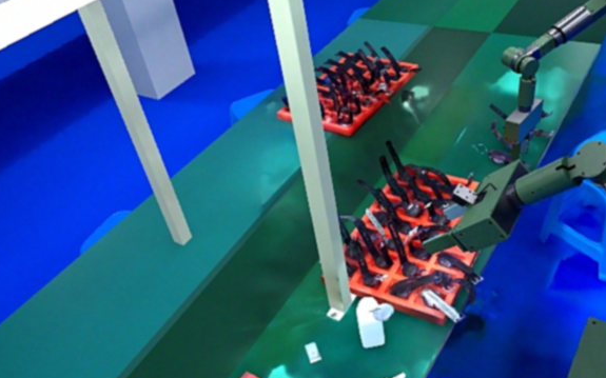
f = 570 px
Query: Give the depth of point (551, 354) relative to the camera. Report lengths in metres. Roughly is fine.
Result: 2.1 m
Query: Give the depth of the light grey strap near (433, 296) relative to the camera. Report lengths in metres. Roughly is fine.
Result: 1.4 m
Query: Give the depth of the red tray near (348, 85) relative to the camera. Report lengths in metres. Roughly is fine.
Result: 2.2 m
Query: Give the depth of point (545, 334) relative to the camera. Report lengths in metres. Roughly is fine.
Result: 2.2 m
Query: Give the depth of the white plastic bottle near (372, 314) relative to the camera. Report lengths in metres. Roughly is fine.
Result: 1.3 m
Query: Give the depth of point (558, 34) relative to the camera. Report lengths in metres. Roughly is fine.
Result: 1.5 m
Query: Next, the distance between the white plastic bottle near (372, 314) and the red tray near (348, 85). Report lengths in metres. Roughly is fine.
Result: 1.1 m
